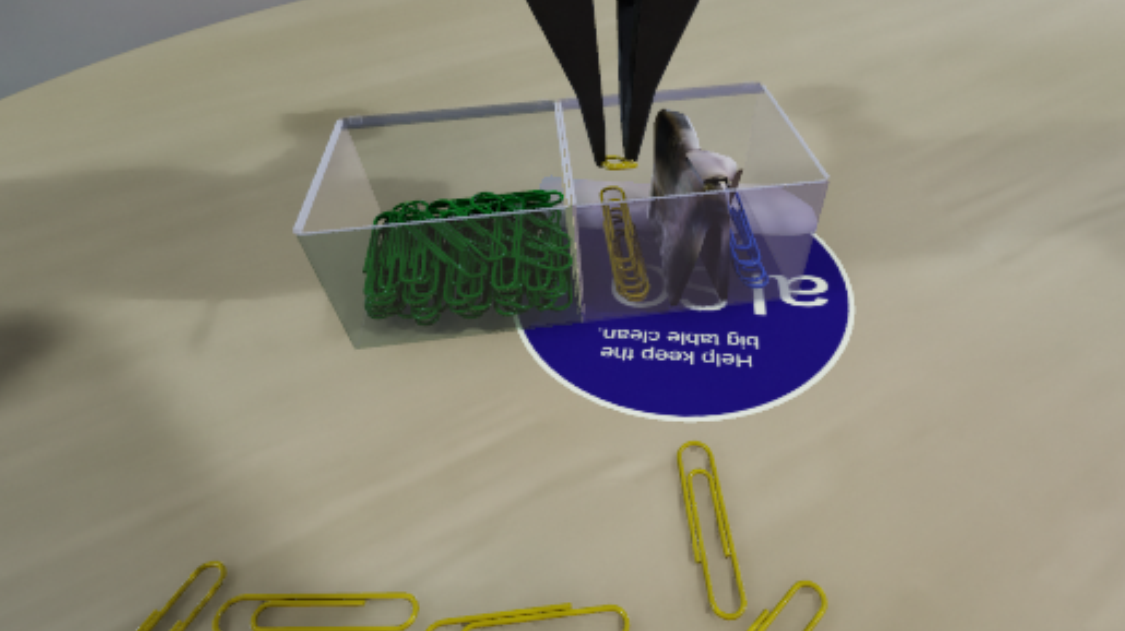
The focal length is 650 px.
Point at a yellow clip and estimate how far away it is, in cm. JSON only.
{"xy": [728, 553], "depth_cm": 16.9}
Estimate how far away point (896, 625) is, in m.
0.156
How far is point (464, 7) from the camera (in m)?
0.490
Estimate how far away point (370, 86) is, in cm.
39.0
